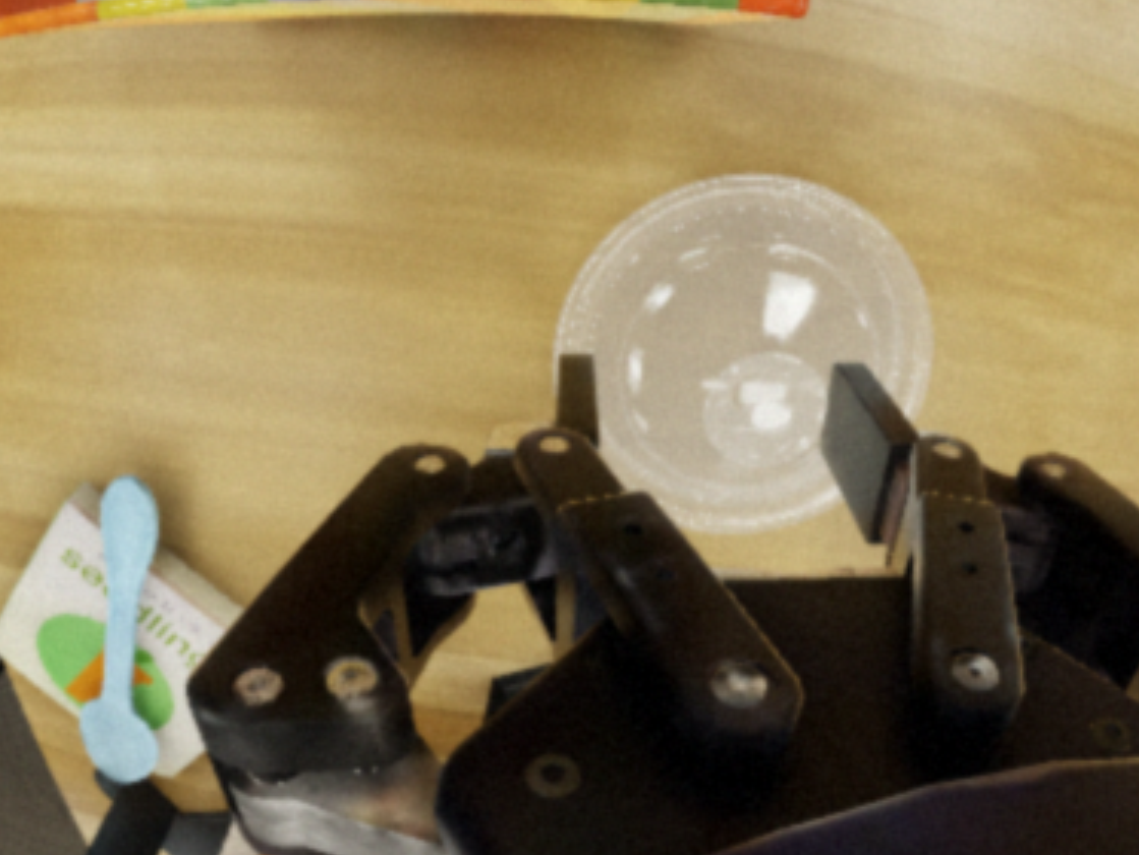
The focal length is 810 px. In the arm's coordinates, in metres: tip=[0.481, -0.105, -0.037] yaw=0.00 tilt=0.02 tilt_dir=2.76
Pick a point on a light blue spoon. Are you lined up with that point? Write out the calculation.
Light blue spoon: at (126, 740)
Where the gripper would land: (705, 374)
Error right in the image: about -0.195 m
Error up in the image: about -0.158 m
Image right, in the arm's axes = (cos(yaw), sin(yaw)) = (cos(0.00), sin(0.00)) = (1.000, 0.000)
Image up, in the arm's axes = (-sin(yaw), cos(yaw)) = (0.000, 1.000)
Move = error right * image right + error up * image up = -0.195 * (1.000, 0.000) + (-0.158) * (0.000, 1.000) = (-0.195, -0.158) m
Target = tip + move = (0.481, -0.105) + (-0.195, -0.158) = (0.286, -0.263) m
Length of the move = sqrt((-0.195)^2 + (-0.158)^2) = 0.251 m
Lined up (within 0.02 m)? 0.251 >= 0.02, so no
